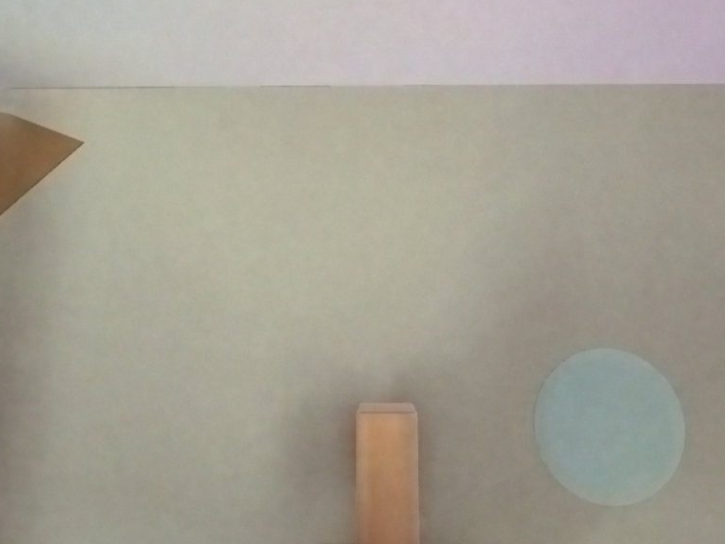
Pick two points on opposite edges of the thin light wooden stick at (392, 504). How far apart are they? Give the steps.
Real size ~ 1.0 cm
Edges: (356, 504), (417, 504)
Size in pixels = 417 - 356 = 61 px
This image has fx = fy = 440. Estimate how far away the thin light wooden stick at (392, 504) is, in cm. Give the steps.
Distance = focal length * real size / size in pixels = 440 * 1.0 / 61 = 7.2 cm
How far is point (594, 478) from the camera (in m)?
0.098
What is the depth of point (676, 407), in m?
0.100
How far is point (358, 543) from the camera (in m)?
0.074
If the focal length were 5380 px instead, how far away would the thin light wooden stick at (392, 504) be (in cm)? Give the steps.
Distance = focal length * real size / size in pixels = 5380 * 1.0 / 61 = 88.2 cm
